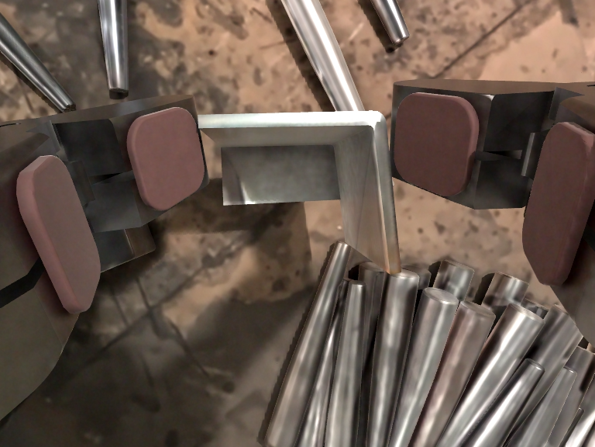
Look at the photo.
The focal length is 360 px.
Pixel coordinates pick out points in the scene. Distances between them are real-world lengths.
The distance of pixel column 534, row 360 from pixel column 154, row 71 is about 31 centimetres.
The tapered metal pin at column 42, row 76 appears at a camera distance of 22 centimetres.
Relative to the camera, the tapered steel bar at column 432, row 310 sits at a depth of 22 centimetres.
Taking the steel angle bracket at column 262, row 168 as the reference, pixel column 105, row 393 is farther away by 6 centimetres.
